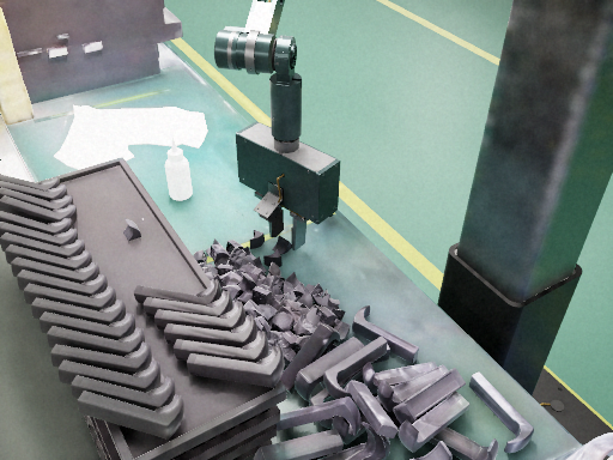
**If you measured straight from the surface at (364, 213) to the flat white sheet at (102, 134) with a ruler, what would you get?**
About 1245 mm.

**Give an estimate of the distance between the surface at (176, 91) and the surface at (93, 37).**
About 191 mm.

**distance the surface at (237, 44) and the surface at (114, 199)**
About 287 mm.

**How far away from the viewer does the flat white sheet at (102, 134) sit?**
About 1172 mm.

